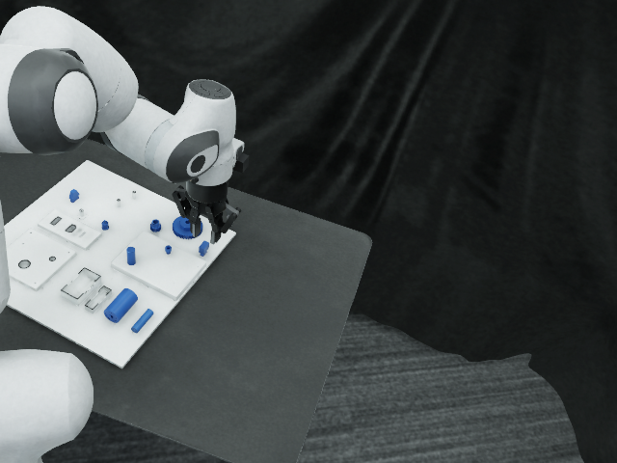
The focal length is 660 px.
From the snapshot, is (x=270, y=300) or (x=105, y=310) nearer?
(x=105, y=310)

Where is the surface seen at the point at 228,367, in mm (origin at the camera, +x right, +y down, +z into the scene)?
(-143, 244, 1201)

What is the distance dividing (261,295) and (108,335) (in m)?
0.297

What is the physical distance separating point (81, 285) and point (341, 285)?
1.662 ft

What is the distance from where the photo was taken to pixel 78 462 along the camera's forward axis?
1787 millimetres

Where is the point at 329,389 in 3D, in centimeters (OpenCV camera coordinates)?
(6.4, 48.7, 205.4)

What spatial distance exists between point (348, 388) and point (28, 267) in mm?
1116

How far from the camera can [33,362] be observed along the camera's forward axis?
2.324 feet

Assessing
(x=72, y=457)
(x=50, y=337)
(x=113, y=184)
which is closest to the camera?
(x=50, y=337)

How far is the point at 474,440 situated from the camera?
6.595 ft

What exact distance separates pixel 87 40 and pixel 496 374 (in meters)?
1.809

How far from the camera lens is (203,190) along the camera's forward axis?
46.61 inches

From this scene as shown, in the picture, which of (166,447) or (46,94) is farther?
(166,447)

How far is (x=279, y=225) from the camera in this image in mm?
1461

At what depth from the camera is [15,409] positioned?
679mm

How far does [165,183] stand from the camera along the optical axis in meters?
1.493

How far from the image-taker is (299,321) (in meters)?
1.293
